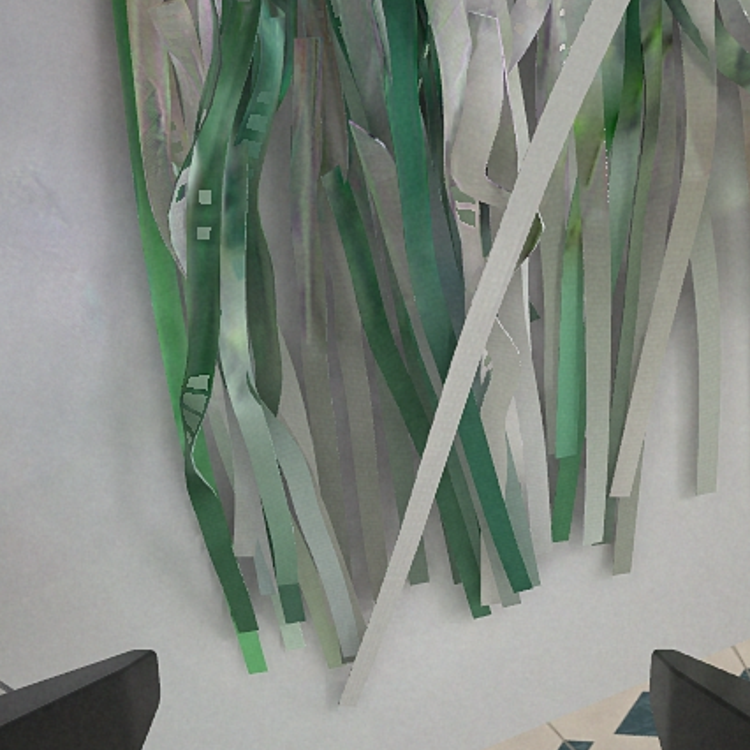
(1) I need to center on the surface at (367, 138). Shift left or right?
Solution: Left for the surface at (367, 138).
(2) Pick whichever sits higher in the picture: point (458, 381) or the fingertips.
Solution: In the picture, point (458, 381) appears higher than the fingertips.
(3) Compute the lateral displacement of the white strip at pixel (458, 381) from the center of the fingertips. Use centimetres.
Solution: Just about 0.9 cm right.
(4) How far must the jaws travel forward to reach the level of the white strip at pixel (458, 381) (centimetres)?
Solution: Close to 15.5 cm.
